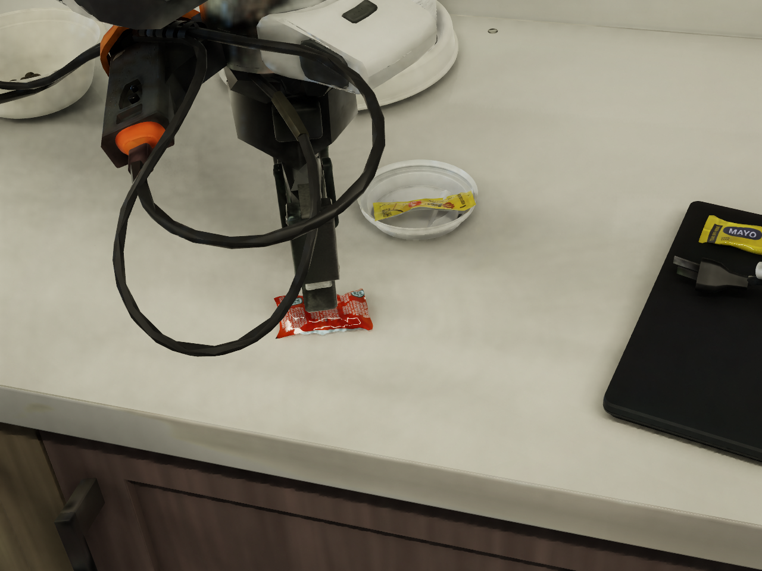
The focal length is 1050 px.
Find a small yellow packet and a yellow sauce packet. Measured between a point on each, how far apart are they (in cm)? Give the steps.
Small yellow packet: at (457, 204), depth ~ 79.4 cm
Yellow sauce packet: at (715, 228), depth ~ 75.4 cm
Gap in the image plane ~ 18.4 cm
Depth gap = 79.4 - 75.4 = 4.0 cm
Total distance = sqrt(gap in the image plane**2 + depth gap**2) = sqrt(18.4**2 + 4.0**2) = 18.8 cm
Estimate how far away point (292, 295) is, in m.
0.509
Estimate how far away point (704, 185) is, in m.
0.832
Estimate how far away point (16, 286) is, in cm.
77.7
